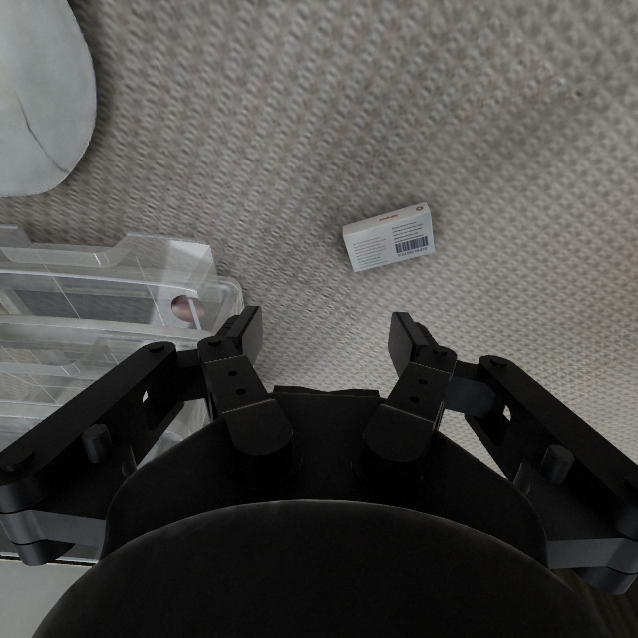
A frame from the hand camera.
What's the depth to the small white box near (394,240)? Answer in a sentence. The camera sees the small white box near (394,240) at a depth of 20.4 cm.
Depth-wise, the spot at pixel (625,576) or the spot at pixel (43,108): which comes first? Answer in a sentence. Of the spot at pixel (43,108) and the spot at pixel (625,576), the one nearer the lens is the spot at pixel (625,576).
For the spot at pixel (634,609) and the spot at pixel (288,455), whose distance to the camera is larger? Answer in a sentence. Measured from the camera, the farther of the spot at pixel (634,609) and the spot at pixel (288,455) is the spot at pixel (634,609).
Camera-to-spot at pixel (398,420) range? Answer in a sentence. The spot at pixel (398,420) is at a depth of 6.7 cm.
What distance is the spot at pixel (619,476) from the camera at? Answer in a sentence. In this image, the depth of the spot at pixel (619,476) is roughly 6.5 cm.
Are the camera and the spot at pixel (594,480) less than 3 cm apart? Reply YES or NO. NO.
Give an estimate of the distance between the spot at pixel (288,455) and the small white box near (394,240). Answer in a sentence. The distance from the spot at pixel (288,455) to the small white box near (394,240) is 17.1 cm.
